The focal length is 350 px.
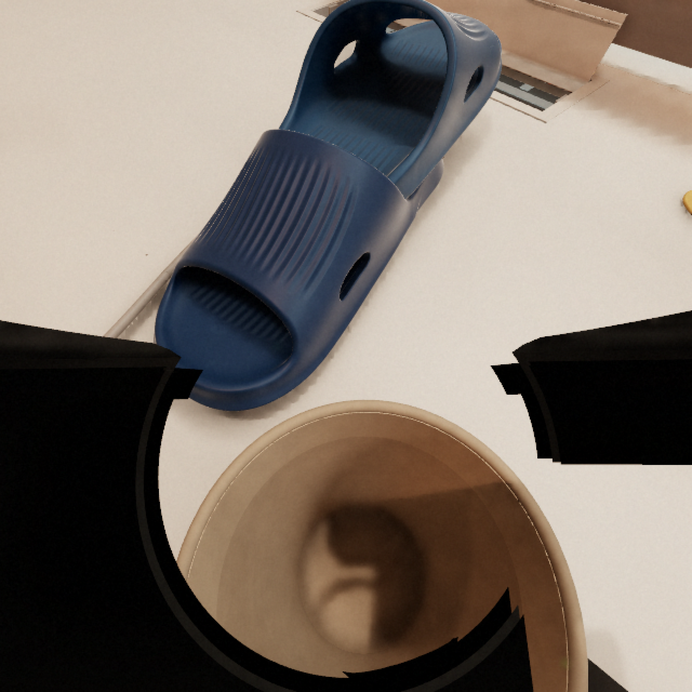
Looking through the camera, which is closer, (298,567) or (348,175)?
(298,567)

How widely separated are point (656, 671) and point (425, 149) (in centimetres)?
27.4

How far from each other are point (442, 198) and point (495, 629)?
314 mm

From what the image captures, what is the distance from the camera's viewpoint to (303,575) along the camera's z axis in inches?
6.01

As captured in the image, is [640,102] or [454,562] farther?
[640,102]

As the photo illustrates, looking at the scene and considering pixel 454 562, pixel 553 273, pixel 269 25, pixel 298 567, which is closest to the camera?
pixel 454 562

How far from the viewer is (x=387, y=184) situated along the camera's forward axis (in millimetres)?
195

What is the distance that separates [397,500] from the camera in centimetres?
14.5

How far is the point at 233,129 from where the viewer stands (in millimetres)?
348

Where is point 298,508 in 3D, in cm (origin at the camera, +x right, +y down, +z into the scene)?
(-1.7, 6.0, 13.0)

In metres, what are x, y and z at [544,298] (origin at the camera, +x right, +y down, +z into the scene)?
(0.132, -0.031, 0.235)

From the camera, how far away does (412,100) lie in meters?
0.269

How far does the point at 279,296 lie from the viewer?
0.572 ft

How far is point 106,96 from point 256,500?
19.19 inches

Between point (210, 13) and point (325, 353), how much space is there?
590mm

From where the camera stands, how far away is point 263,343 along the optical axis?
197mm

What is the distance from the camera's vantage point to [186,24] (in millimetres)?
484
